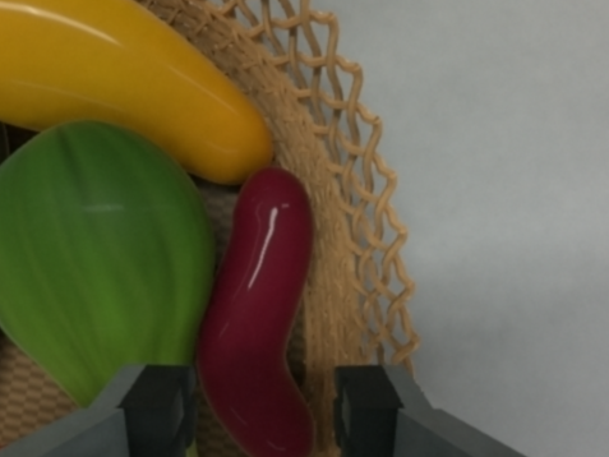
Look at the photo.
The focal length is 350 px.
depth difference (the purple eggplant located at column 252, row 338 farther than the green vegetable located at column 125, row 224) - 2.3 centimeters
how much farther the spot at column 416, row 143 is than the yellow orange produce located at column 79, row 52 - 6.2 centimeters
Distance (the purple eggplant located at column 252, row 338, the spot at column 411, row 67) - 14.7 centimeters
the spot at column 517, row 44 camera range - 18.5 centimeters
